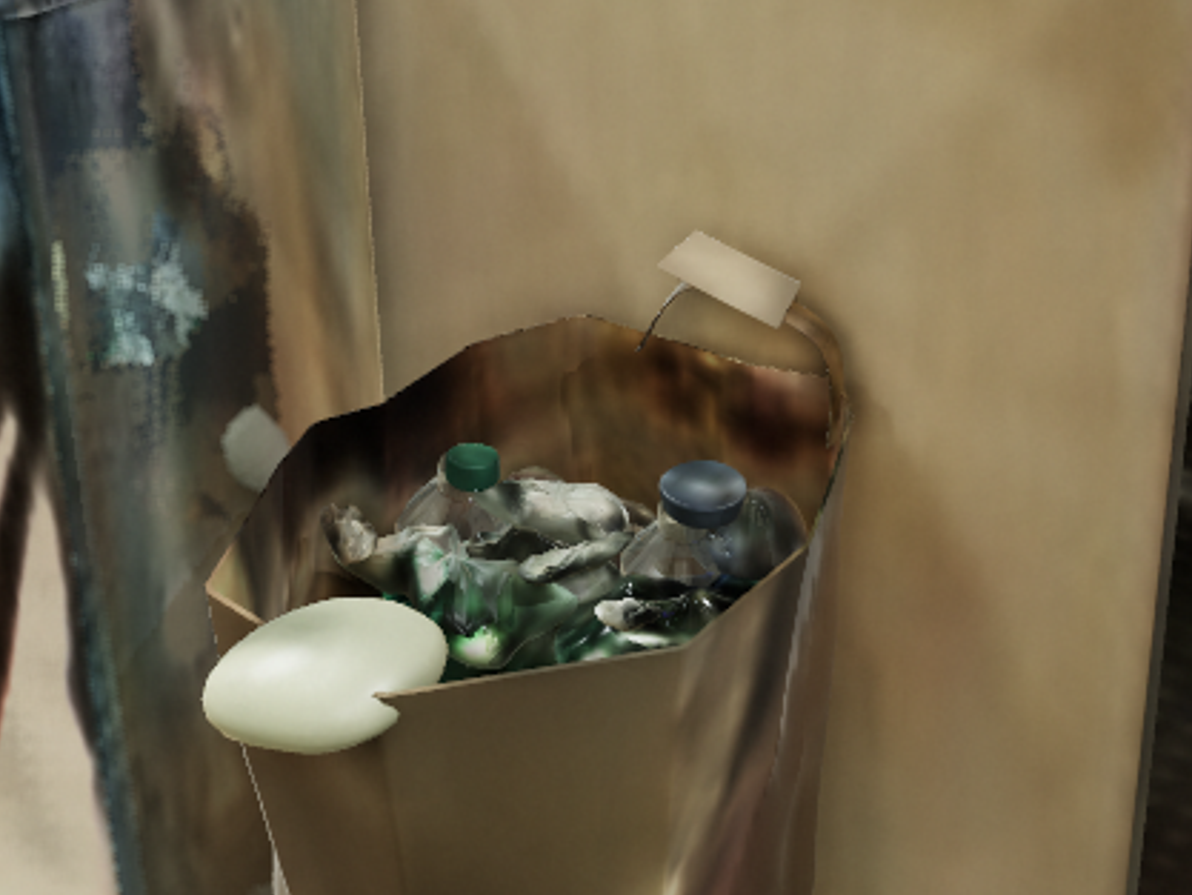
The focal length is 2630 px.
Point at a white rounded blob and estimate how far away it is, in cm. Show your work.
Pixel: (307, 656)
Opposite edges: (206, 717), (445, 637)
Size in the image = sqrt((445 - 206)^2 + (717 - 637)^2) = 252 px
Actual size ≈ 11.1 cm
Distance from the camera = focal length * actual size / size in the image = 2630 * 11.1 / 252 = 115.8 cm
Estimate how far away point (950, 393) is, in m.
1.32
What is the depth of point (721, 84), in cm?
131.5
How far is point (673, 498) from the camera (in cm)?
130.9
